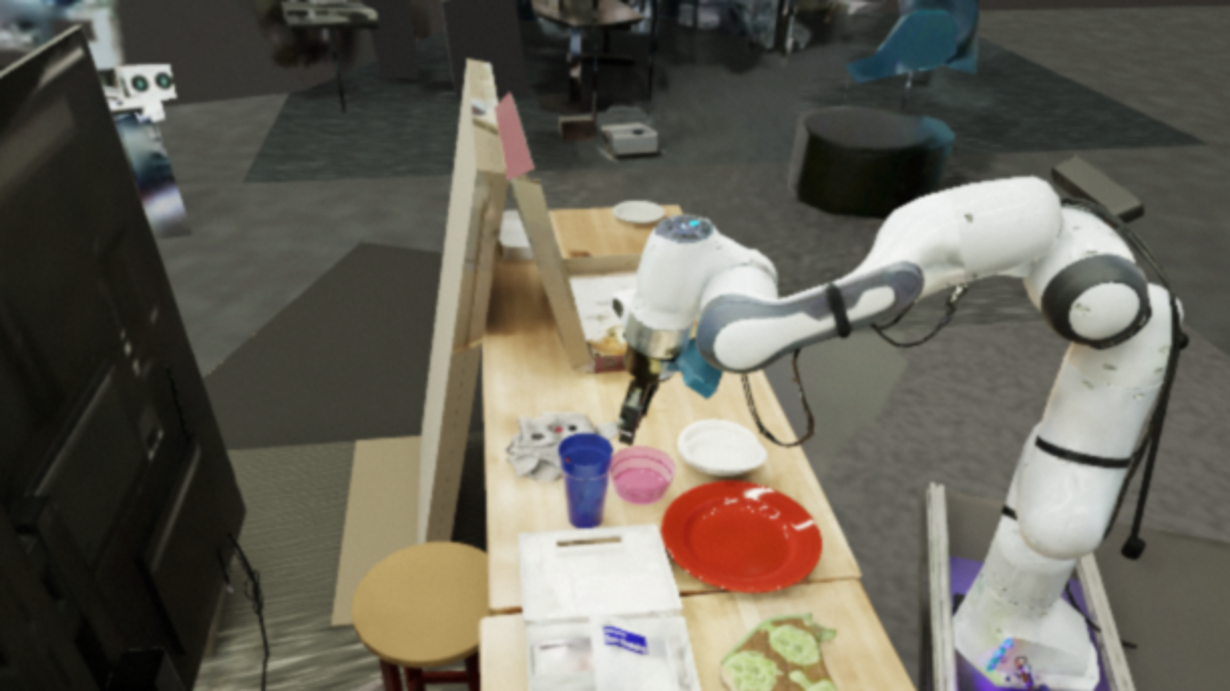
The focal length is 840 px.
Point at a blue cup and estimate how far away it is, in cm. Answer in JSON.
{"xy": [581, 491], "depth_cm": 135.1}
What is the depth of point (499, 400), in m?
1.712
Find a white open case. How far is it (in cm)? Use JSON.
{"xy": [585, 573], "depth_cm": 133.1}
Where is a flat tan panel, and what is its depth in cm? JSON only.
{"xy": [394, 509], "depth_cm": 281.6}
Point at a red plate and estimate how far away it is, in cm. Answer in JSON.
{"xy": [732, 525], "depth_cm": 141.8}
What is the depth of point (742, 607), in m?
1.282
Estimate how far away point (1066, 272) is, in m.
0.919
